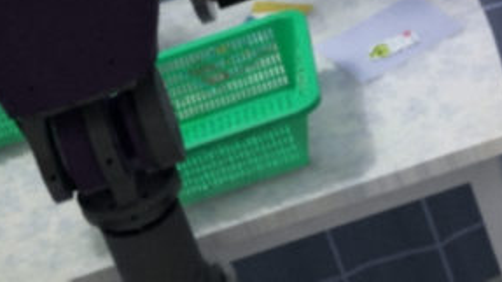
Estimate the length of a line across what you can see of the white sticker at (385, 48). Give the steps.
True span: about 7.0 cm
Opposite edges: (367, 56), (416, 35)
Span in pixels = sqrt((416 - 367)^2 + (56 - 35)^2) = 53 px
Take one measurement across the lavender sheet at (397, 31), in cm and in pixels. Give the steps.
True span: about 15.6 cm
Opposite edges: (339, 64), (439, 9)
Span in pixels = sqrt((439 - 339)^2 + (64 - 9)^2) = 114 px
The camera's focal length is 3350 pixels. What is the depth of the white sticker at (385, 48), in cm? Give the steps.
Depth = focal length * true span / span in pixels = 3350 * 7.0 / 53 = 442.5 cm
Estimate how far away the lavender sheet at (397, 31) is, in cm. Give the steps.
Depth = focal length * true span / span in pixels = 3350 * 15.6 / 114 = 458.4 cm
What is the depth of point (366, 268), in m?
4.926
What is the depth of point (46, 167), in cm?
389.3
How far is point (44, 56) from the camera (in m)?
3.796
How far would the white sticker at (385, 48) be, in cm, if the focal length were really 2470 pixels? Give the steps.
Depth = focal length * true span / span in pixels = 2470 * 7.0 / 53 = 326.2 cm
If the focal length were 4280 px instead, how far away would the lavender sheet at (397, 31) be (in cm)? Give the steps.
Depth = focal length * true span / span in pixels = 4280 * 15.6 / 114 = 585.7 cm
